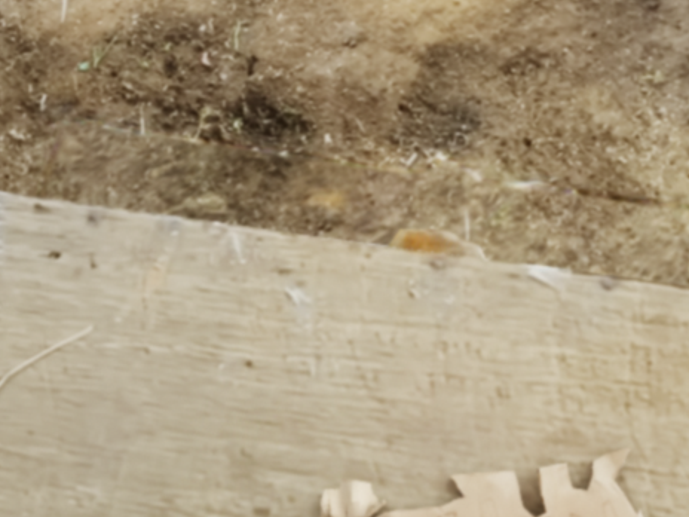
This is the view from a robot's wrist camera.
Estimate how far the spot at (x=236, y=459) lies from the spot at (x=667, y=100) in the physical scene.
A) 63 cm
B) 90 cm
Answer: A
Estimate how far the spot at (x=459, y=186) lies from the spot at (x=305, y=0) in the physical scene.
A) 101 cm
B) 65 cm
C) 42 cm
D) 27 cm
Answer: D
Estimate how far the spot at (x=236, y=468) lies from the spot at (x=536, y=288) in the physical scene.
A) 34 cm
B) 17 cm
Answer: B
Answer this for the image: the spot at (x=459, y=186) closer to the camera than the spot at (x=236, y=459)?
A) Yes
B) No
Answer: B
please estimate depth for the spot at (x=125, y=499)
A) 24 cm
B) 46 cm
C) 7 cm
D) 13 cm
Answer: A
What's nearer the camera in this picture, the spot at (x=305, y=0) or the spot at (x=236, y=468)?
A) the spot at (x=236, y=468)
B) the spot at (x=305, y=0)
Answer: A
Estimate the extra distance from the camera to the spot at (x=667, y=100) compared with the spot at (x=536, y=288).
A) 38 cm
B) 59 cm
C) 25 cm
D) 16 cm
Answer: A
